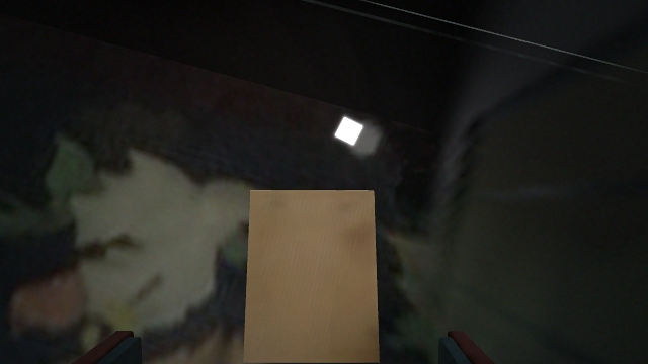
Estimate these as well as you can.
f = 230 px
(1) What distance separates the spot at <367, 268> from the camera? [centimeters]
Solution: 11 cm
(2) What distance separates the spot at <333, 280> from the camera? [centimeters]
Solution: 11 cm
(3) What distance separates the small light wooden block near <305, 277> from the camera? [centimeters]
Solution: 11 cm
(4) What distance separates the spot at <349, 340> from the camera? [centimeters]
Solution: 11 cm
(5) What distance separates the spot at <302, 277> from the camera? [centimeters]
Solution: 11 cm
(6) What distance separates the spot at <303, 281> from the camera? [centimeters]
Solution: 11 cm
